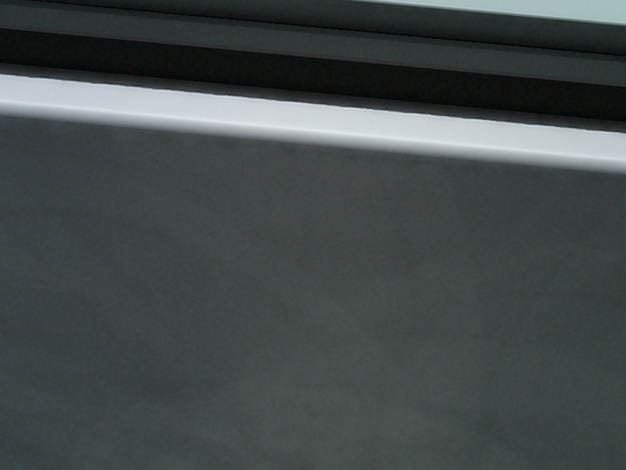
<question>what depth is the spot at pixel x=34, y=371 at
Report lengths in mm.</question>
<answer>313 millimeters</answer>
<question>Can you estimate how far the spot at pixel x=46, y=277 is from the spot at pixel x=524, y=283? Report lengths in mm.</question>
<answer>68 millimeters</answer>
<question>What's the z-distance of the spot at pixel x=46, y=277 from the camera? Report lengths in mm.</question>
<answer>295 millimeters</answer>
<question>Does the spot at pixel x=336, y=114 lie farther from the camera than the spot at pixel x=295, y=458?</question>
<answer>no</answer>
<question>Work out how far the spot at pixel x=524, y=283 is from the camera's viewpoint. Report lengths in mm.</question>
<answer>286 millimeters</answer>
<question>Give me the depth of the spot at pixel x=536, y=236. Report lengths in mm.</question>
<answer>279 millimeters</answer>
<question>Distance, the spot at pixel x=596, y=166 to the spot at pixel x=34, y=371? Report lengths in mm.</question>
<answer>96 millimeters</answer>
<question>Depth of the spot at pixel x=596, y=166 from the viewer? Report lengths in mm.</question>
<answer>268 millimeters</answer>
